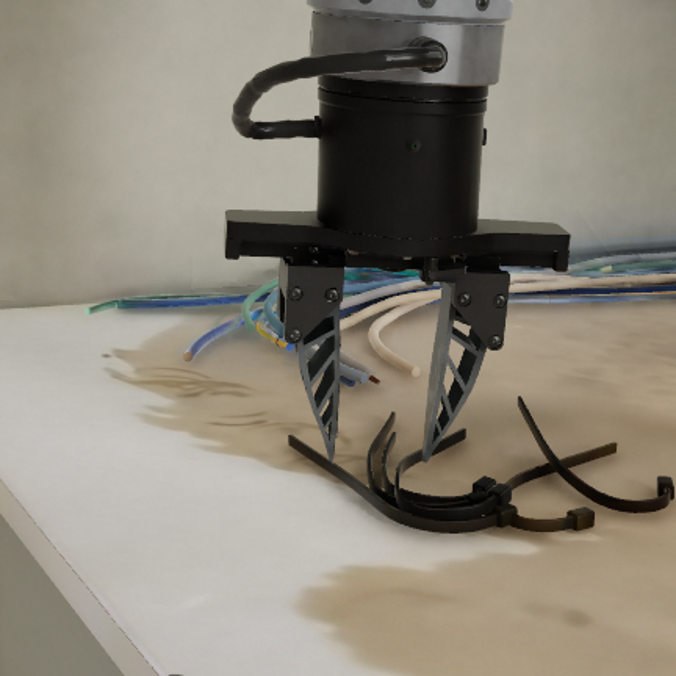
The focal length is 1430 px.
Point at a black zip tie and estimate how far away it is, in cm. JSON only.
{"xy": [584, 520], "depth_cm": 59.0}
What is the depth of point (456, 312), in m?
0.599
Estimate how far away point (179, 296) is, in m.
0.924
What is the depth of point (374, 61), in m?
0.479
